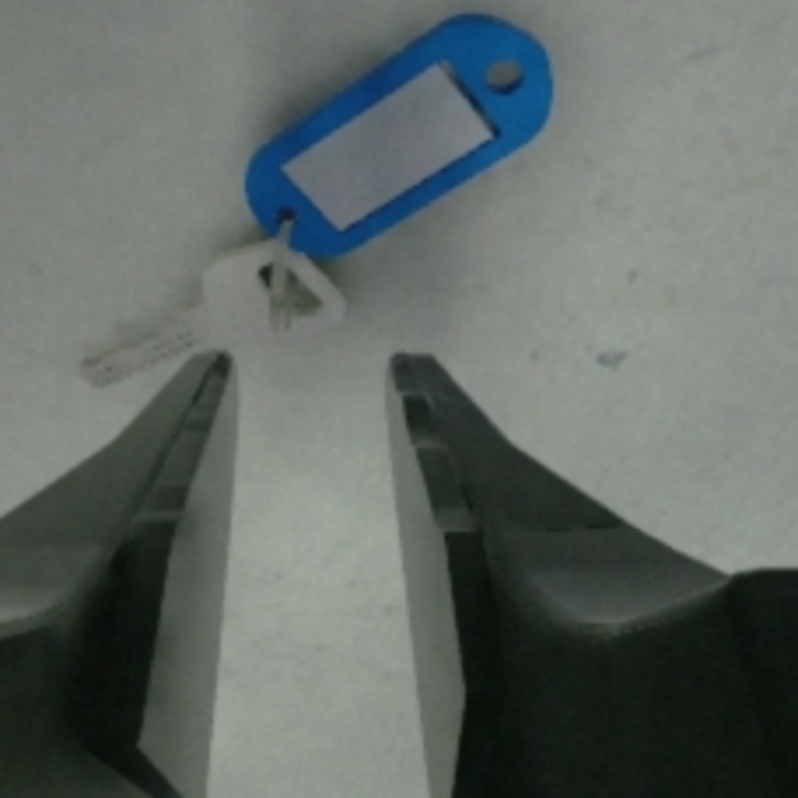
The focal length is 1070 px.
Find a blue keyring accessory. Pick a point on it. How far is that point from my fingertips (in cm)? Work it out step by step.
Where the fingertips would meet: pixel (311, 343), depth: about 14.5 cm
Blue keyring accessory: pixel (383, 176), depth: about 16.1 cm
Ahead = object depth - fingertip depth = 16.1 - 14.5 = 1.6 cm
Right of the fingertips: about 1.1 cm
Down from the fingertips: about -2.5 cm
Total distance = sqrt(ahead^2 + right^2 + down^2) = sqrt(1.6^2 + 1.1^2 + (-2.5)^2) = 3.2 cm
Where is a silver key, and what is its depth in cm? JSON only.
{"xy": [229, 281], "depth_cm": 17.4}
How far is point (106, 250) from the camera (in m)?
0.175
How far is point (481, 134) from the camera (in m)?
0.156
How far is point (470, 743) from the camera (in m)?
0.090
